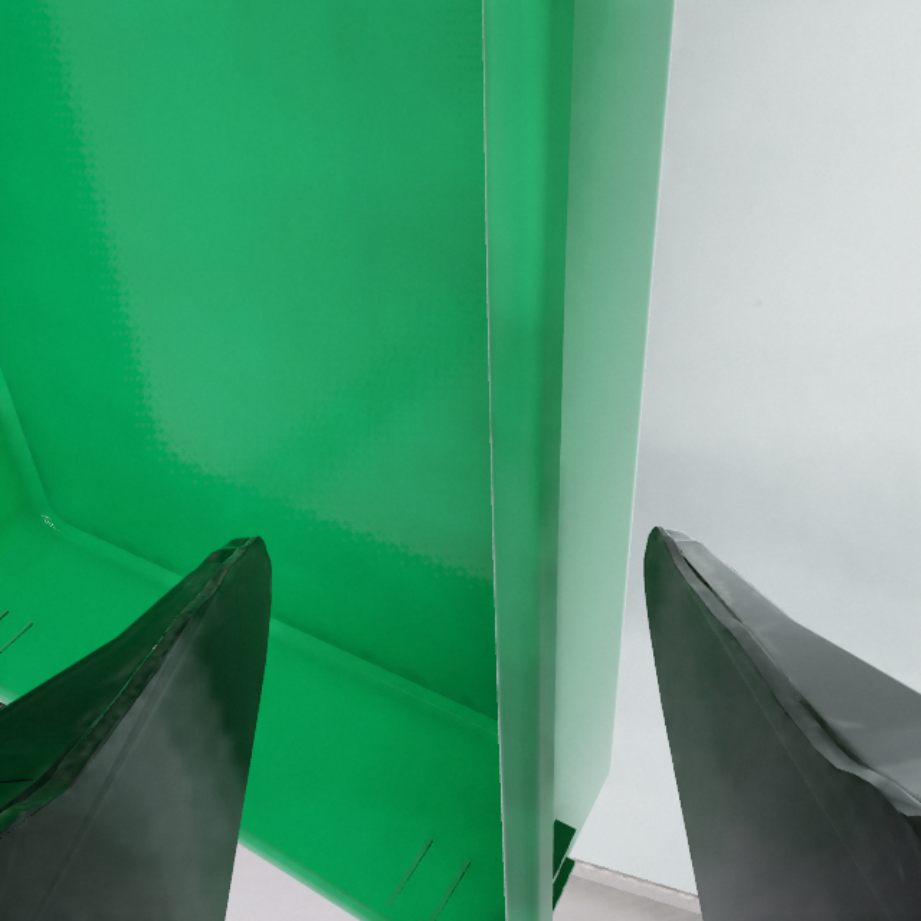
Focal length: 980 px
Advance the TCP 20 cm along its approach direction: would it remain short of the spot at (275, 323)? Yes or no?
Answer:
No.
how much distance between gripper fingers and the spot at (16, 140)
Tell me briefly.
Answer:
It measures 19.2 cm.
distance gripper fingertips→the spot at (10, 422)? Tell me briefly.
Answer:
It measures 25.5 cm.
does the gripper need to shift right to line up with the spot at (275, 323)
Yes or no?
Answer:
No.
